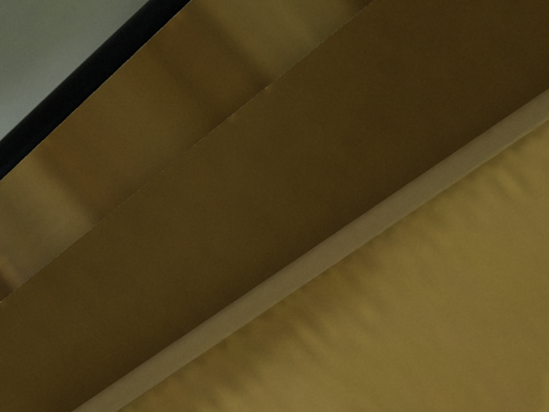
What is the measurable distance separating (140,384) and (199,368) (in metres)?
0.025

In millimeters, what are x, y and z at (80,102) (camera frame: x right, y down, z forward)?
(-61, -33, 213)

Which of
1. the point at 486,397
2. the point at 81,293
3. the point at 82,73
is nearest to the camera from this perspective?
the point at 486,397

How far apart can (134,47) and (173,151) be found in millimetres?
38

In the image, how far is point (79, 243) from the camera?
0.626ft

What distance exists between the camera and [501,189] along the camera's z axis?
0.129 m

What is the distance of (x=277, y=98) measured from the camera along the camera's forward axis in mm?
191

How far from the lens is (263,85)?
0.201 metres

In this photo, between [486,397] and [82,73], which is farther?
[82,73]

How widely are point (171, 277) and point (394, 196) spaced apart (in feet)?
0.215

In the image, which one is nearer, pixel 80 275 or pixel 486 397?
pixel 486 397

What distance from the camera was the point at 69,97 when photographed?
8.37 inches

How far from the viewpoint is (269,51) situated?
201 mm

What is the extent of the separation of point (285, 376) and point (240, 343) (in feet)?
0.034

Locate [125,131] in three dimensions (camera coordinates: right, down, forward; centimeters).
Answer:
(-4.4, -2.2, 20.1)

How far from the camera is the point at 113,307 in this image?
0.191m

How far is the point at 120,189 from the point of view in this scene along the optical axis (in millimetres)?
201

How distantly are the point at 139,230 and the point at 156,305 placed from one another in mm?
22

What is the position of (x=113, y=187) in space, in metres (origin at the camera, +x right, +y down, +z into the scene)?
(-0.048, -0.006, 0.201)

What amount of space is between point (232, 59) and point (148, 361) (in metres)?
0.090

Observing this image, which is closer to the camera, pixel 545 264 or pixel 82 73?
pixel 545 264

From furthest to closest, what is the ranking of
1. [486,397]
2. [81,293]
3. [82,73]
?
[82,73], [81,293], [486,397]

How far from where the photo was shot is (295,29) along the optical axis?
201 millimetres
